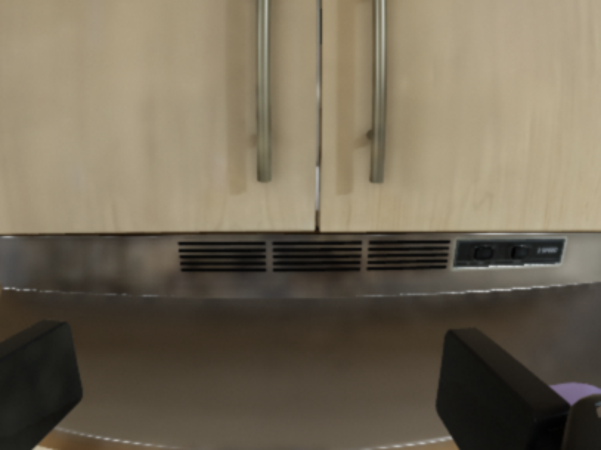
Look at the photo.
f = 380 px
The depth at the door located at (523, 112) is 31 centimeters.
The 3D distance between the spot at pixel (589, 186) and the door located at (523, 112) comes to 13 centimeters.
The distance between the lens and the spot at pixel (589, 186) is 34 centimeters.
Behind the spot at pixel (415, 40), at a greater camera distance, sits the spot at pixel (225, 233), by 5 centimeters.
Measured from the camera, the spot at pixel (281, 399) is 28 centimeters away.
The camera sees the spot at pixel (0, 136) at a depth of 30 centimeters.
The spot at pixel (363, 84) sits 30 centimeters from the camera.
